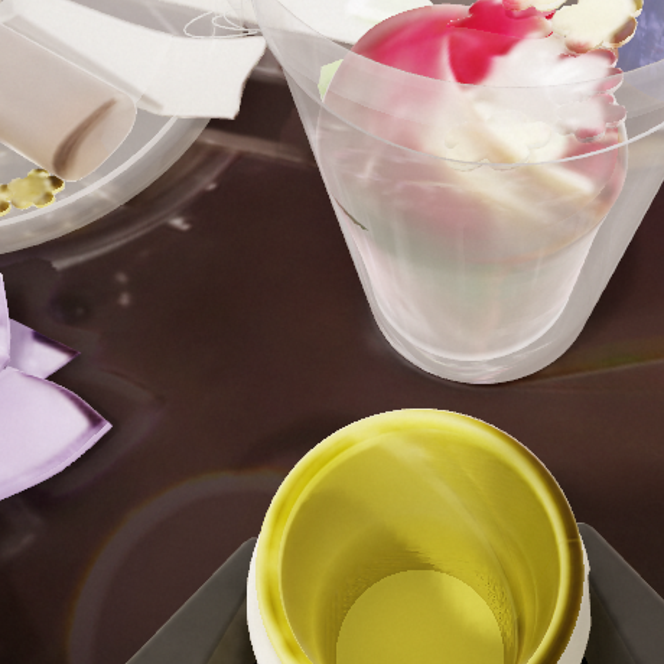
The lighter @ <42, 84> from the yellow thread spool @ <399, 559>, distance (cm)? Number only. 13.2
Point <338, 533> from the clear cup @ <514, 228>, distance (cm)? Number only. 4.7
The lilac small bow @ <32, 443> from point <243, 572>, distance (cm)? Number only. 9.4
